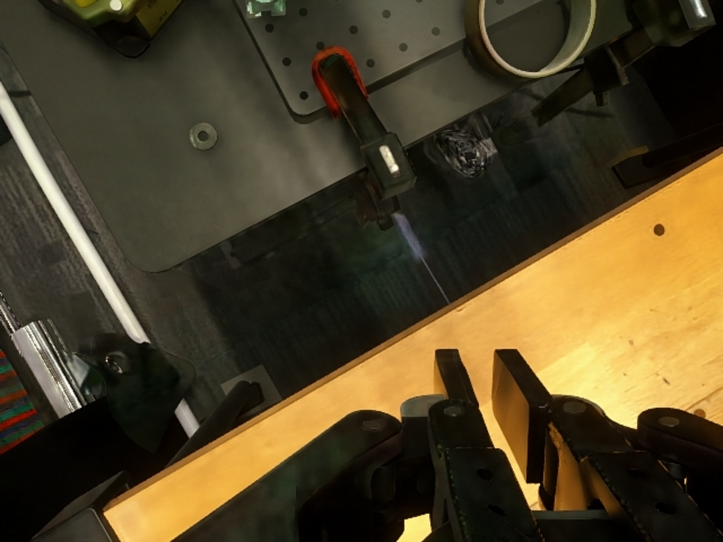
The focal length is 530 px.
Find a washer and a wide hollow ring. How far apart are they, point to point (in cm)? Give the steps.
Washer: at (193, 138), depth ≈ 36.3 cm
Wide hollow ring: at (571, 51), depth ≈ 36.6 cm
Gap across the image ≈ 26.5 cm
Depth gap = 36.6 - 36.3 = 0.3 cm
Total distance = √(gap across the image² + depth gap²) = √(26.5² + 0.3²) = 26.5 cm
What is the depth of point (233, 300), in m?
1.197
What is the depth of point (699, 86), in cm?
113.8
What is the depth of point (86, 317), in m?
1.174
